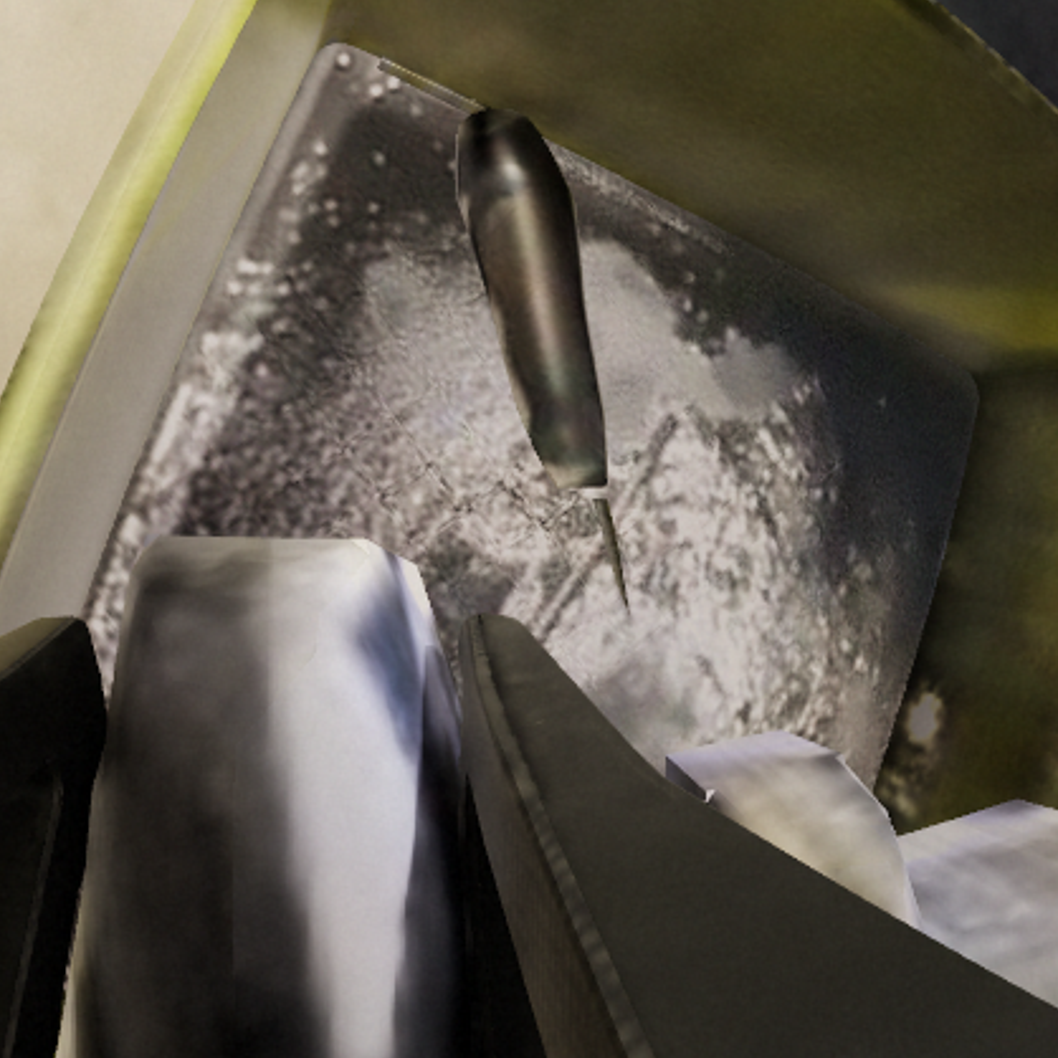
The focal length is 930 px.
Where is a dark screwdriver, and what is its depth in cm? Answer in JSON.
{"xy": [545, 282], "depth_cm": 30.0}
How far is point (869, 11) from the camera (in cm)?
20.5
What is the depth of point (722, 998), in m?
0.028
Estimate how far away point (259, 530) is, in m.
0.280
